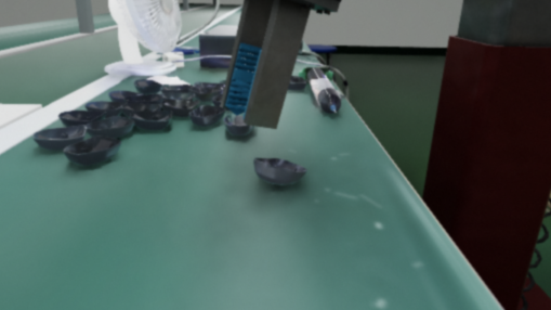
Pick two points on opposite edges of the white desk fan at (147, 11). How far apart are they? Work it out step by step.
Actual span ≈ 12.1 cm
Edge pixels: (109, 9), (180, 13)
Span in pixels = √((180 - 109)² + (13 - 9)²) = 71 px
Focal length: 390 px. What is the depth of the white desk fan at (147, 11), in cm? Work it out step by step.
Depth = focal length · actual span / span in pixels = 390 · 12.1 / 71 = 66.5 cm
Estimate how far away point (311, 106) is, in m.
0.53
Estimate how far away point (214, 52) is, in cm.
74.3
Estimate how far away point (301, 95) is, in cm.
58.3
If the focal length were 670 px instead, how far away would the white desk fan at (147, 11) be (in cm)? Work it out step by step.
Depth = focal length · actual span / span in pixels = 670 · 12.1 / 71 = 114.2 cm
